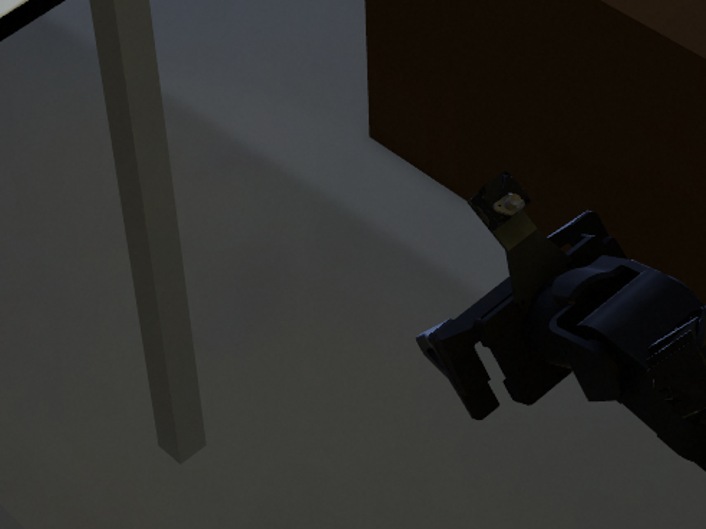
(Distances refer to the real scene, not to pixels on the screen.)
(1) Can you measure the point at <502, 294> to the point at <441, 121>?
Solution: about 126 cm
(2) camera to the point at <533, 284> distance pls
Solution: about 122 cm
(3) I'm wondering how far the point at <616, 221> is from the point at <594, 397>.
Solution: about 116 cm
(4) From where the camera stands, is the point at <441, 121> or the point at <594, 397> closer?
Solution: the point at <594, 397>
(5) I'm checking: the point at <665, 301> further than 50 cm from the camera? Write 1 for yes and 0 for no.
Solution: 1
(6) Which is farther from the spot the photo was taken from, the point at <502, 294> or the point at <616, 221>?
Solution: the point at <616, 221>
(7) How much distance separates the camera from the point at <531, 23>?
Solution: about 223 cm
